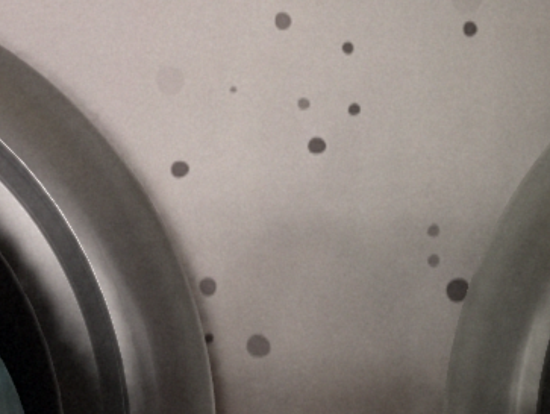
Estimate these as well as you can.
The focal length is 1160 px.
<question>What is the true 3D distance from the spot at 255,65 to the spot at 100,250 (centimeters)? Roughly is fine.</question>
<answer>4 centimeters</answer>
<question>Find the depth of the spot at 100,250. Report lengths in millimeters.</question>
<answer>159 millimeters</answer>
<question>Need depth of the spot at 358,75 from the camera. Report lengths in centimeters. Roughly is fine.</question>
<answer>17 centimeters</answer>
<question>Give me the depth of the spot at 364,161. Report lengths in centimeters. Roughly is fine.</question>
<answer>17 centimeters</answer>
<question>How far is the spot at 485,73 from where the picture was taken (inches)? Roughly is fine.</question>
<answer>7 inches</answer>
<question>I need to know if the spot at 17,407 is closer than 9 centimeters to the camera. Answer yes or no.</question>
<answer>No</answer>
